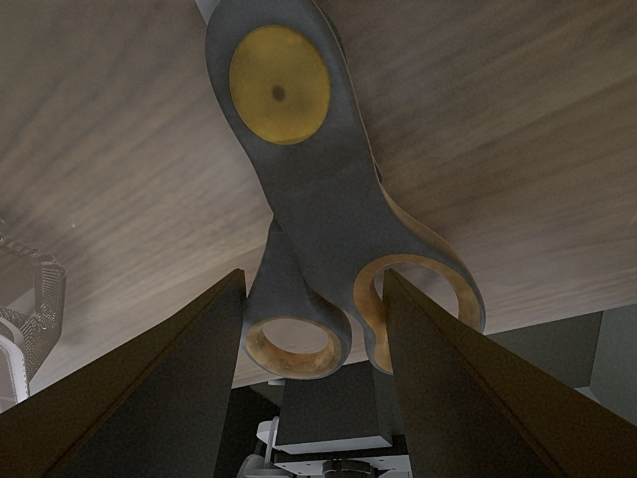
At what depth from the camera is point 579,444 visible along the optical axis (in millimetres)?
26

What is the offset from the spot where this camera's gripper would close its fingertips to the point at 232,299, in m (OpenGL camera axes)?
(-0.024, -0.001, 0.012)

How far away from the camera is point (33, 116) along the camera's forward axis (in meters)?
0.08

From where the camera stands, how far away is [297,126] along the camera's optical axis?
0.04 meters

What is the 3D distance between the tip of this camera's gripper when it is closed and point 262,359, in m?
0.04

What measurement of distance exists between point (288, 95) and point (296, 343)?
14.5 cm

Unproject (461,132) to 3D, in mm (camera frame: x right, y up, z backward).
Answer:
(45, 33, -74)

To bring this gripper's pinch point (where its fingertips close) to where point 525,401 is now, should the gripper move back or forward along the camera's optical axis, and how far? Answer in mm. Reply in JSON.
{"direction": "back", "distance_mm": 47}

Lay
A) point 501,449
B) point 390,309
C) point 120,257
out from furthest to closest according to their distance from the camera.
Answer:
point 120,257
point 390,309
point 501,449

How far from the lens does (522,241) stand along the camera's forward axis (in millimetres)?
96

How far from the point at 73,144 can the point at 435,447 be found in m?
0.14

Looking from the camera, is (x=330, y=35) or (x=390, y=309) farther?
(x=390, y=309)

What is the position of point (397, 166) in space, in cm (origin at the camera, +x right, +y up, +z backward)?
(2.7, 2.5, -8.1)

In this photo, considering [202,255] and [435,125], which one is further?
[202,255]

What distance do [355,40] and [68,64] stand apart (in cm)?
8.4

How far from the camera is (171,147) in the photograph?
0.08 m

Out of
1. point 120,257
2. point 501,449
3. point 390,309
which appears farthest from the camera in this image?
point 120,257

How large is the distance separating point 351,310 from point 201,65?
0.08 m

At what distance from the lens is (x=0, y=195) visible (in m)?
0.10

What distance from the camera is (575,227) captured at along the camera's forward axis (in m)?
0.09

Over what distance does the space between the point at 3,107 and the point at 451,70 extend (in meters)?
0.14

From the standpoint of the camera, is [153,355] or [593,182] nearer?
[153,355]

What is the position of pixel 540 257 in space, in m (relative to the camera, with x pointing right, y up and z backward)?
(0.094, -0.008, -0.100)

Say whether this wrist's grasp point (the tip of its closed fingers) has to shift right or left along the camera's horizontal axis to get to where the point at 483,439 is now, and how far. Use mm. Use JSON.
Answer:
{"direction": "right", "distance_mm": 23}

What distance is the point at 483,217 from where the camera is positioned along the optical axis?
9.1cm

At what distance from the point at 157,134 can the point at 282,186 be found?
0.06 meters

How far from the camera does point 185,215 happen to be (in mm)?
99
